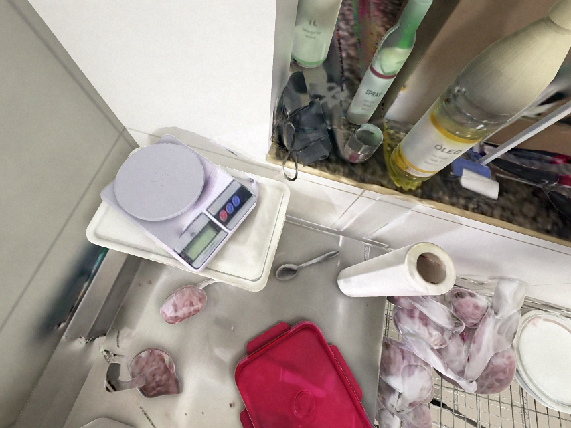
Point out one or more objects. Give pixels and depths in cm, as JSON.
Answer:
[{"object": "round white lid", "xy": [553, 346], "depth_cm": 72.6}, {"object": "small kitchen scale", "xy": [204, 208], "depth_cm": 35.4}, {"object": "metal spoon", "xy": [281, 273], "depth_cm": 59.4}, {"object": "yellow cooking oil bottle", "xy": [538, 54], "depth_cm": 23.5}]

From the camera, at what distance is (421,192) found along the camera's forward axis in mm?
439

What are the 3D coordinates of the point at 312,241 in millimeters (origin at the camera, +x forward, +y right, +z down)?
(639, 70, 73)

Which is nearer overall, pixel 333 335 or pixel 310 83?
pixel 310 83

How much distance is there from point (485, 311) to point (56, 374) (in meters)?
1.002

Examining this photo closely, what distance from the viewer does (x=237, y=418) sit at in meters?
0.485

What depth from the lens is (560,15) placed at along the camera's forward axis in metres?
0.217

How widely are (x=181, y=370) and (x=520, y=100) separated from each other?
71.3cm

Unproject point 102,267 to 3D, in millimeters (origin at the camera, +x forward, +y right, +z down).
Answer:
(463, -386, 111)

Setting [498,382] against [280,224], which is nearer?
[280,224]

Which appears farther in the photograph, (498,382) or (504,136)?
(498,382)

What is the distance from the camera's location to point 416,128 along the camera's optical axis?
37.0cm

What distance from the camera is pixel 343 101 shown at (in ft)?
1.636

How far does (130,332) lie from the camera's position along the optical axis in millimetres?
514

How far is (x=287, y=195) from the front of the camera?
0.409m

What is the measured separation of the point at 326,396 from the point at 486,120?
567 mm

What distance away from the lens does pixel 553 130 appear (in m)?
0.443

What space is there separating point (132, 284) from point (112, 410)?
0.253 metres
